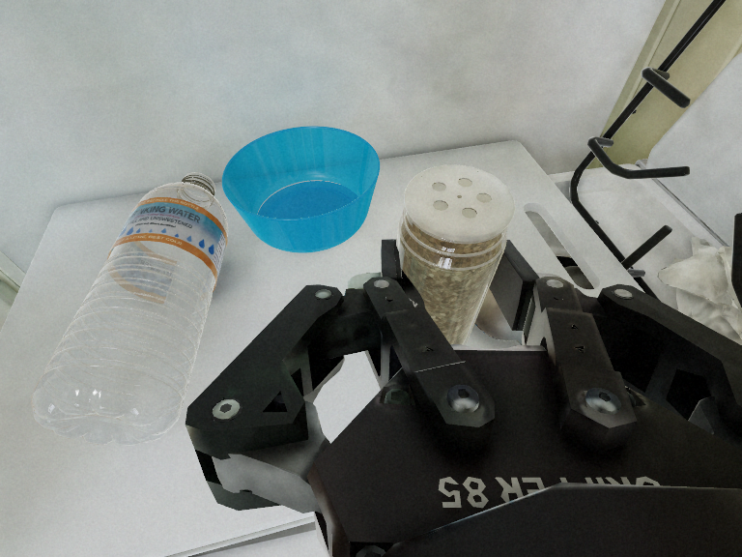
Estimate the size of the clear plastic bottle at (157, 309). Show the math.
Physical size ~ 16.3 cm
Edge pixels: (85, 441), (217, 200)
Size in pixels = sqrt((217 - 85)**2 + (441 - 200)**2) = 275 px
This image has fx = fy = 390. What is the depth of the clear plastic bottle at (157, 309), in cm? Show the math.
Distance from the camera = focal length * physical size / size in pixels = 390 * 16.3 / 275 = 23.1 cm
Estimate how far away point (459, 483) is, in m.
0.068
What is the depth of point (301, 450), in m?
0.079
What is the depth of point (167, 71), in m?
0.288
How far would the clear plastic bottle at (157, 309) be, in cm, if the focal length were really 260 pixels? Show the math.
Distance from the camera = focal length * physical size / size in pixels = 260 * 16.3 / 275 = 15.4 cm
